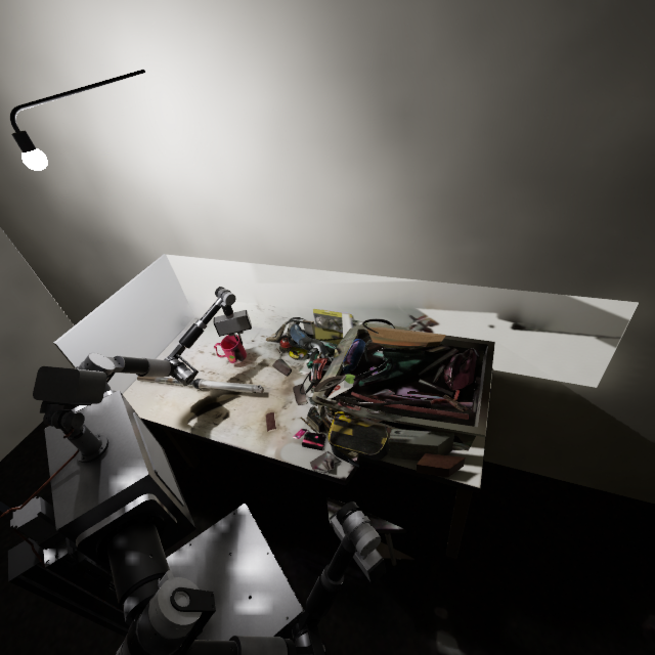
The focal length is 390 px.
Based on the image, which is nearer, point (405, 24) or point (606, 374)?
point (405, 24)

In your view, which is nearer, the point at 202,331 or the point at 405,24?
the point at 405,24

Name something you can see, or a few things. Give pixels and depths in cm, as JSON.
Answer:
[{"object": "pink mug", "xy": [231, 350], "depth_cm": 179.1}]

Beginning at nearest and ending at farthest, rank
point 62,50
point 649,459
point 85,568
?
point 85,568 → point 62,50 → point 649,459

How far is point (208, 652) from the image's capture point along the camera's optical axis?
728 millimetres

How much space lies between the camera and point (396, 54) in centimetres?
106.2

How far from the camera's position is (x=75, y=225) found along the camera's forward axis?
2099mm

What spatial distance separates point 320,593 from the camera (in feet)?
2.751

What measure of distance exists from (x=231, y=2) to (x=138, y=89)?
0.515 meters

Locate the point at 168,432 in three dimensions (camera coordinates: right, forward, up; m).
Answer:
(-0.866, 2.100, -0.571)

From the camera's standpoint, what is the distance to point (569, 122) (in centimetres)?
102.0

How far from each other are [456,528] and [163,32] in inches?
83.05

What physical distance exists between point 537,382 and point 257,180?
1416 millimetres

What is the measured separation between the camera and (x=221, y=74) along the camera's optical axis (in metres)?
1.273

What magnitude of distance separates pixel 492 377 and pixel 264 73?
1.466 metres

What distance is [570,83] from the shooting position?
3.177 feet

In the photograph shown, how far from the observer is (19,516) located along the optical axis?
2.771 feet

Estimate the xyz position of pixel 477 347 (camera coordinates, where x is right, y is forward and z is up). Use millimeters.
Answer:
(617, 1587, -82)
